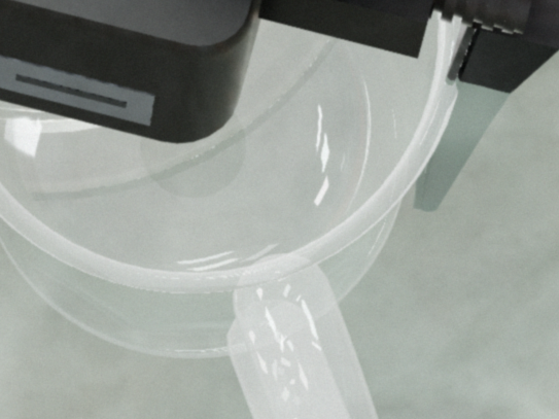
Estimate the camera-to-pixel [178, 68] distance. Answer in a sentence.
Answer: Along the camera's viewing axis, pixel [178, 68] is 46.5 centimetres out.
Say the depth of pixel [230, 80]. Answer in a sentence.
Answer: Pixel [230, 80] sits 47.1 centimetres from the camera.
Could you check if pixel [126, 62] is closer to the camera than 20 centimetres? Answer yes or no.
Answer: No.
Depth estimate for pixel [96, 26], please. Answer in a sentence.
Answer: In camera coordinates, pixel [96, 26] has a depth of 46.2 centimetres.
